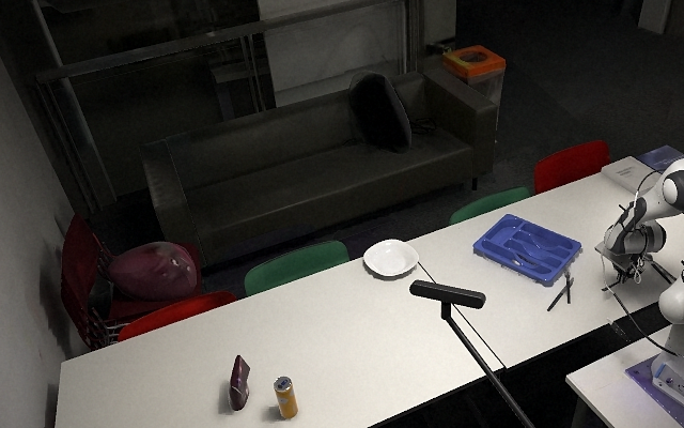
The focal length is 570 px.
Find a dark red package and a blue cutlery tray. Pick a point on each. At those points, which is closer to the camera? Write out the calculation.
Dark red package: at (235, 398), depth ≈ 184.0 cm
Blue cutlery tray: at (524, 243), depth ≈ 239.9 cm
Compare the depths: 184.0 < 239.9
Closer to the camera: dark red package
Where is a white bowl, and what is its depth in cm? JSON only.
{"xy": [375, 258], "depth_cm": 239.5}
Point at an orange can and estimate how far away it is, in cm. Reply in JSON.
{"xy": [286, 404], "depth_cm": 178.8}
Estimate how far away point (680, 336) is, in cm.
165.9
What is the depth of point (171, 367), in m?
2.048
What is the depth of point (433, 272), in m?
2.313
